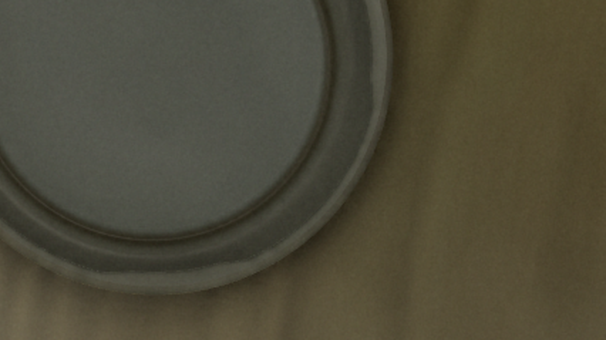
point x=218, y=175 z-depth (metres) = 0.36
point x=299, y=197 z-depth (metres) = 0.37
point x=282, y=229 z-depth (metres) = 0.36
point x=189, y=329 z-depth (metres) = 0.36
